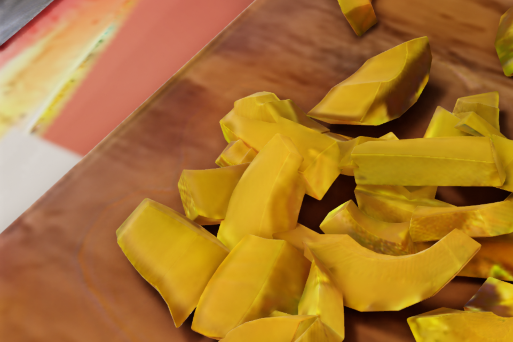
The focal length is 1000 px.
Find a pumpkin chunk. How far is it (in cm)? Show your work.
Location: (387, 78)
Edge pixels: (338, 124), (430, 50)
Apparent size = sqrt((430 - 338)^2 + (124 - 50)^2) = 118 px
True size ≈ 5.3 cm
Distance from the camera = focal length * true size / apparent size = 1000 * 5.3 / 118 = 44.9 cm
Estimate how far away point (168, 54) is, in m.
0.510
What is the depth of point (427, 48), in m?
0.436
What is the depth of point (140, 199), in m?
0.418
